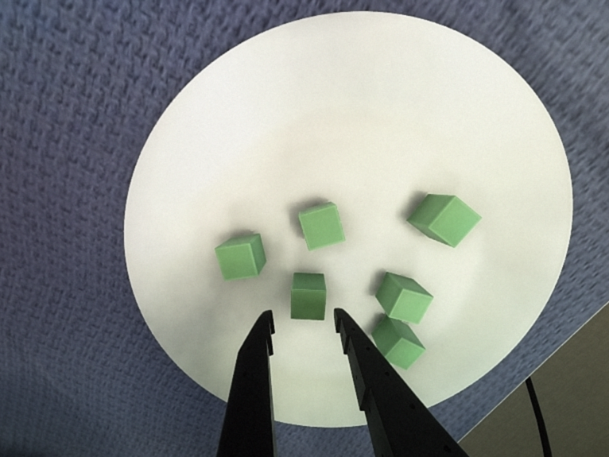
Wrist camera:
Q1. Tell me the distance from the viewpoint to the green cube at (x=304, y=297). Use millimeters. Answer in a sentence.
A1. The camera is 102 mm from the green cube at (x=304, y=297).

Q2. What's the depth to the point at (x=432, y=275) in millimeters? Tell me briefly.
A2. Depth: 121 mm.

Q3. Where along the depth axis is the point at (x=337, y=70), counting from the camera in millimeters? Tell me briefly.
A3. 85 mm from the camera.

Q4. hey which is further back, the point at (x=606, y=207) or the point at (x=114, y=5)
Tell me briefly.
A4. The point at (x=606, y=207).

Q5. Is the point at (x=207, y=72) more distant from the camera than 36 mm?
A5. Yes.

